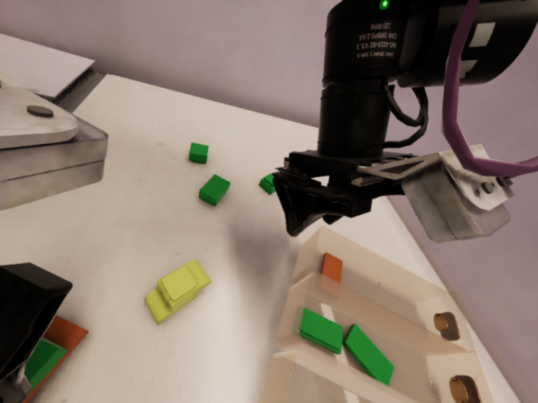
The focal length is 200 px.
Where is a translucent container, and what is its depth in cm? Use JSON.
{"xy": [387, 277], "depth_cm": 33.1}
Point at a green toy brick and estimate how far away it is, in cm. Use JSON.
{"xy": [212, 192], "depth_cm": 32.1}
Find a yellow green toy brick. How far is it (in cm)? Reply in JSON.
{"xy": [191, 271], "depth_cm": 22.3}
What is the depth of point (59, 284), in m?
0.077
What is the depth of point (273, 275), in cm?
29.4
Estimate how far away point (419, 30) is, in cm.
13.9
